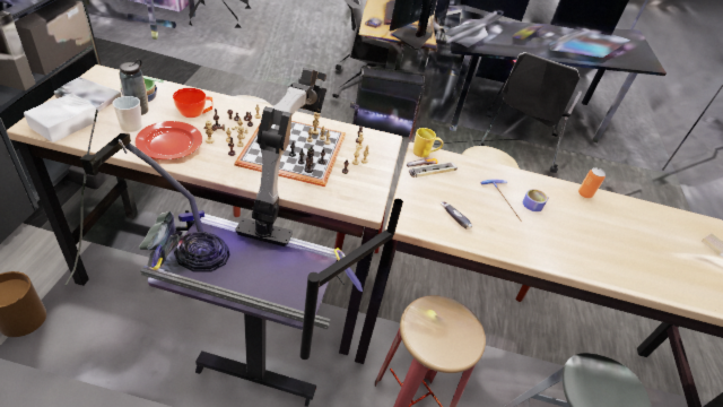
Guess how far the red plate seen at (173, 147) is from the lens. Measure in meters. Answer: Somewhere near 1.97 metres.
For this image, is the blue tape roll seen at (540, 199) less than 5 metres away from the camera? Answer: yes
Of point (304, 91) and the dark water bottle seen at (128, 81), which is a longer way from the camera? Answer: Looks like the dark water bottle seen at (128, 81).
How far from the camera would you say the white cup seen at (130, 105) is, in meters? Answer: Roughly 2.02 metres.
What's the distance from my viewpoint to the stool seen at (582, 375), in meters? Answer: It's roughly 1.90 metres from the lens.
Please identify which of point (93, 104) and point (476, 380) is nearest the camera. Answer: Closer: point (93, 104)
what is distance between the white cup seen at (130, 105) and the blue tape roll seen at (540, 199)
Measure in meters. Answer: Roughly 1.75 metres in a straight line.
